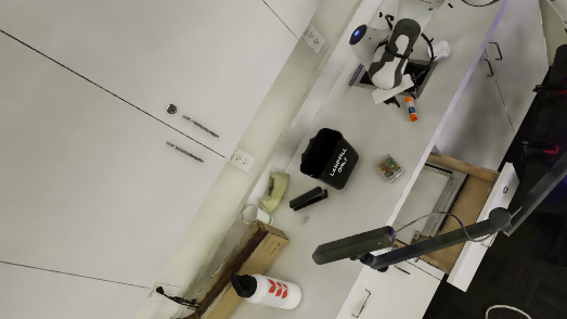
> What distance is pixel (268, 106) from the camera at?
155.7 cm.
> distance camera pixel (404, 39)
85.9 cm.
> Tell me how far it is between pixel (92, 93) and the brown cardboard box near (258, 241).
79.2 cm.
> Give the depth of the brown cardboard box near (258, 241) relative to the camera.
145.2 cm.
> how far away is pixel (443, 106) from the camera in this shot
123.3 cm.
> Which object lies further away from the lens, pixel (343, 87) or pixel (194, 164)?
Pixel (343, 87).
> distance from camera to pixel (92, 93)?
90.3 cm.
